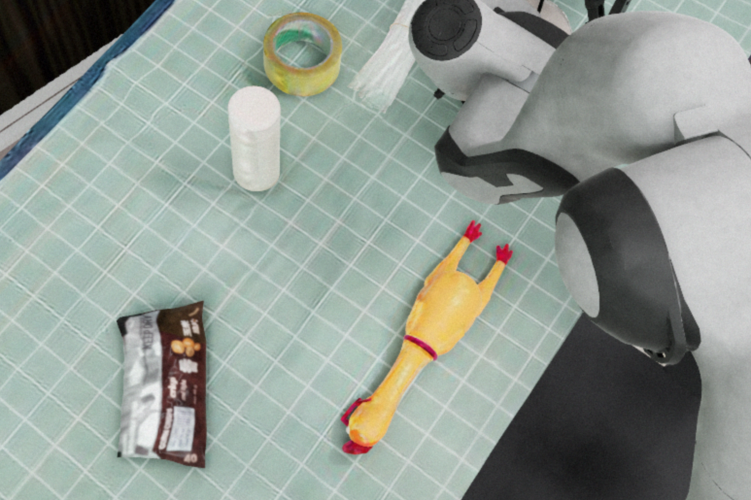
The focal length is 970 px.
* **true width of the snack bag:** 96mm.
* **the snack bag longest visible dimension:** 176mm.
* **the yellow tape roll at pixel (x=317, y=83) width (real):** 103mm.
